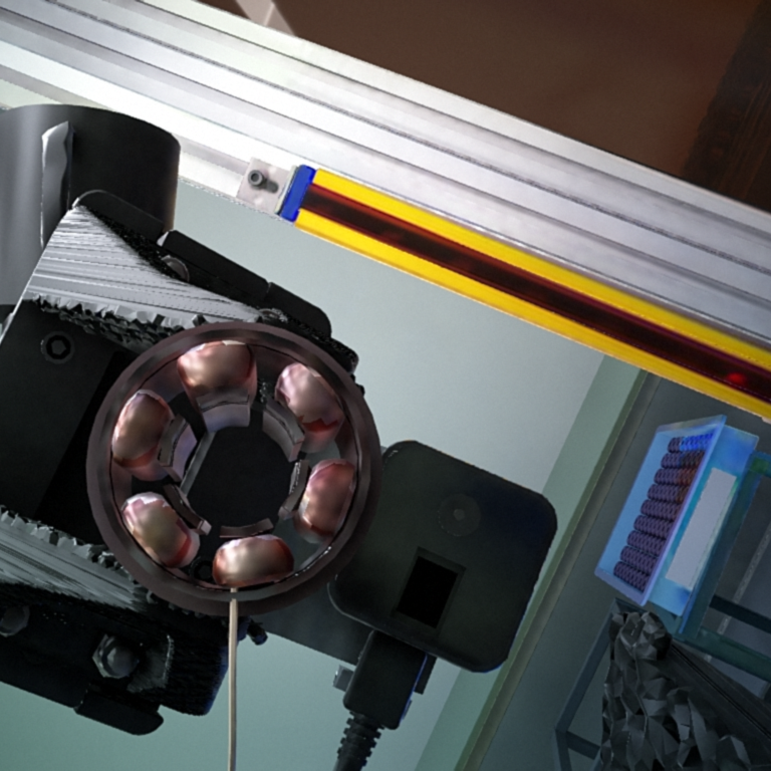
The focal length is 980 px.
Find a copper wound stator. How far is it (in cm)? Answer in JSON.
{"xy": [169, 366], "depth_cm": 12.1}
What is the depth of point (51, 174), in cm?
25.2
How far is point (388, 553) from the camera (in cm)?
21.3
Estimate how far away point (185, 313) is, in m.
0.142
